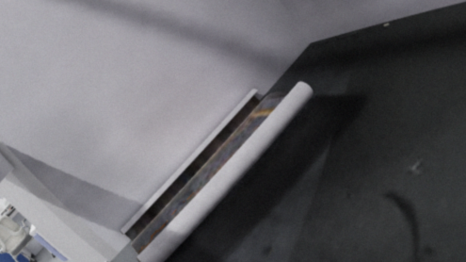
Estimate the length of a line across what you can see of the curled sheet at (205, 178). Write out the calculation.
Actual size ≈ 41.7 cm
Endpoints: (136, 252), (286, 92)
Apparent size = sqrt((286 - 136)^2 + (252 - 92)^2) = 219 px
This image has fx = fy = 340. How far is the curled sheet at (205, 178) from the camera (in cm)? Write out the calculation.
Distance = focal length * actual size / apparent size = 340 * 41.7 / 219 = 64.7 cm
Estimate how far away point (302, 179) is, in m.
0.451
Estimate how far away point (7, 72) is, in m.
0.570
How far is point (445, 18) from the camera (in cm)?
48.0
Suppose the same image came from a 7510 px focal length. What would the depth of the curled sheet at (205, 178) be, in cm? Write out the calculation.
Distance = focal length * actual size / apparent size = 7510 * 41.7 / 219 = 1430.0 cm
